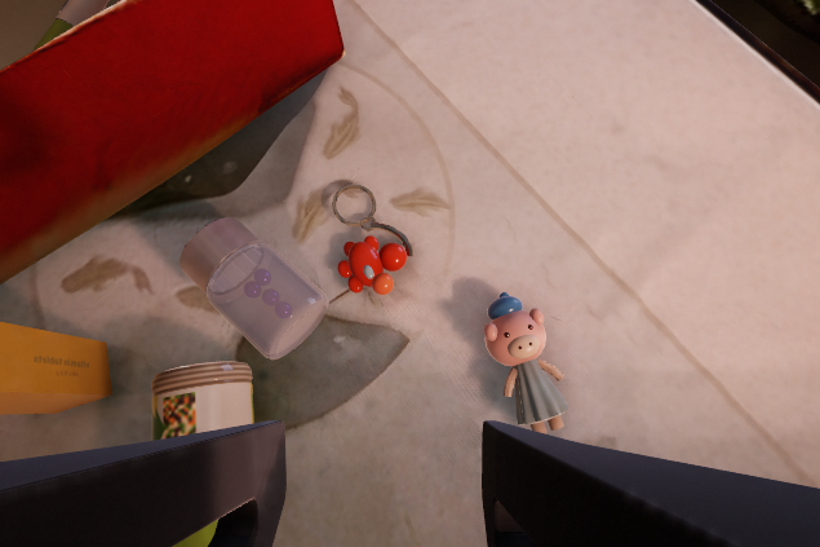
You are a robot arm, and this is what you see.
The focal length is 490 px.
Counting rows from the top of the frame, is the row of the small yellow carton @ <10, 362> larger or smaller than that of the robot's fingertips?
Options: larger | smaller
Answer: smaller
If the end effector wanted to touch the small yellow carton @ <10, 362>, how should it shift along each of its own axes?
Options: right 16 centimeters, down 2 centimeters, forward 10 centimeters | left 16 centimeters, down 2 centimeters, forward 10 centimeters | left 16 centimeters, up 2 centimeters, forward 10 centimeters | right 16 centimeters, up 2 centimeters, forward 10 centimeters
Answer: left 16 centimeters, down 2 centimeters, forward 10 centimeters
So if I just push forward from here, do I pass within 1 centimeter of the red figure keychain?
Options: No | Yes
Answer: No
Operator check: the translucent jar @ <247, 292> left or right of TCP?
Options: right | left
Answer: left
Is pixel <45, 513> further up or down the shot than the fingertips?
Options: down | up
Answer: down
